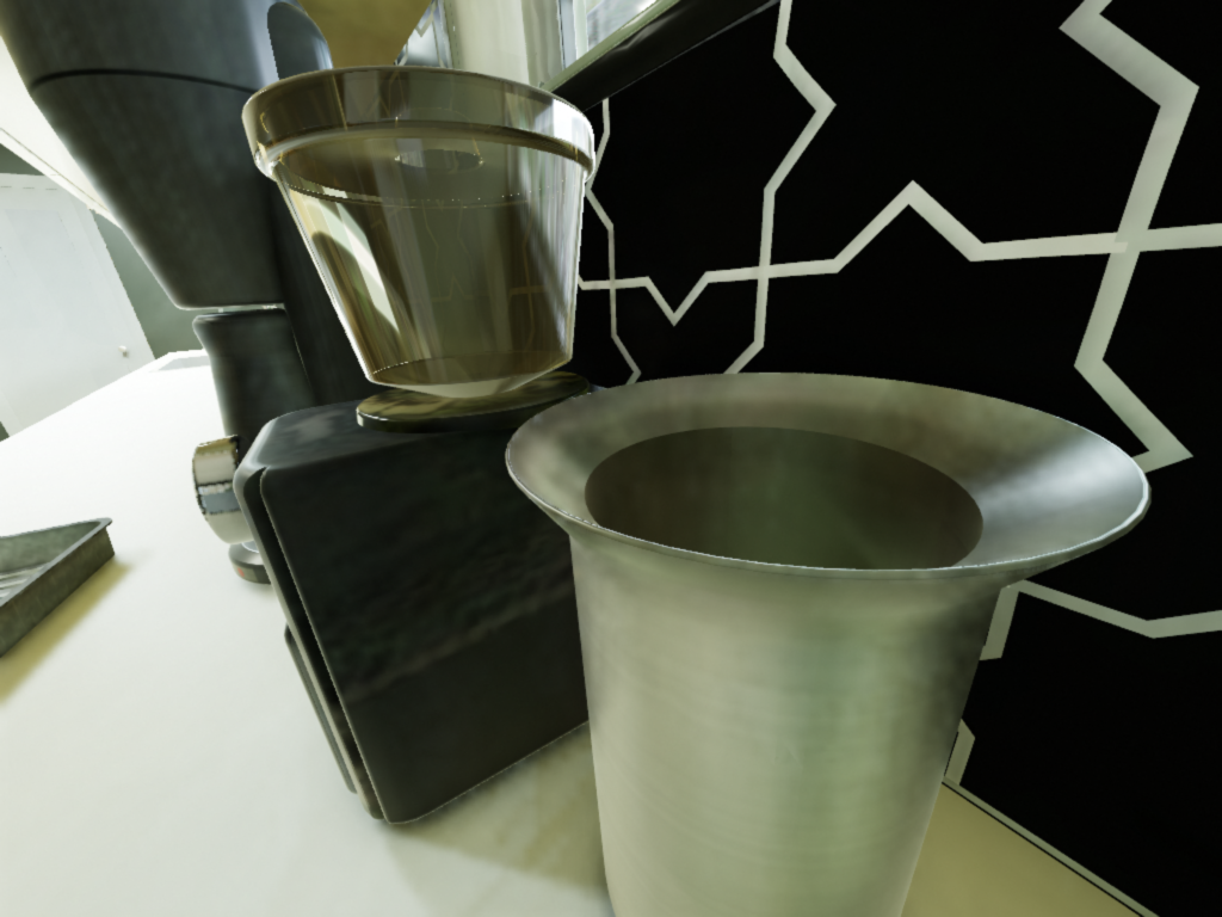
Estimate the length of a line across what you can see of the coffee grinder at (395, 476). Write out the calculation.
Real size ≈ 26.8 cm
Edges: (377, 820), (418, 65)
Apparent size = √((418 − 377)² + (820 − 65)²) = 756 px
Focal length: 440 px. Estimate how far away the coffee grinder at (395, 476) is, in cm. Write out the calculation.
Distance = focal length × real size ÷ apparent size = 440 × 26.8 ÷ 756 = 15.6 cm
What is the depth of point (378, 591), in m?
0.153
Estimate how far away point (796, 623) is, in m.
0.070
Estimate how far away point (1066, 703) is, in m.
0.152
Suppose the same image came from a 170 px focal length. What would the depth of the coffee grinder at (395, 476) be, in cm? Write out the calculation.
Distance = focal length × real size ÷ apparent size = 170 × 26.8 ÷ 756 = 6.0 cm
